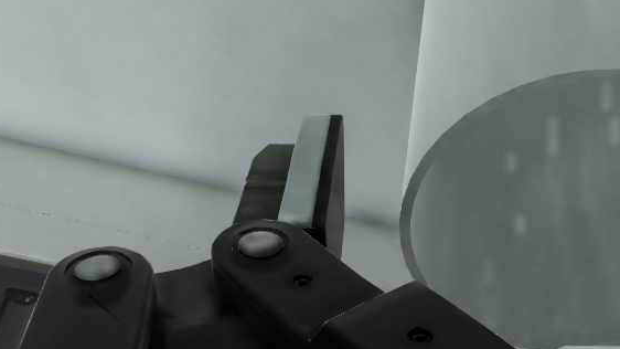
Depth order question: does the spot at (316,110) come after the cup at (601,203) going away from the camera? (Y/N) Y
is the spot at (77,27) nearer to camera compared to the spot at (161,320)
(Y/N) N
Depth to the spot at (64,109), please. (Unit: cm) 28.4
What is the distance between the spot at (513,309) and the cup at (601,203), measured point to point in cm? 3.7
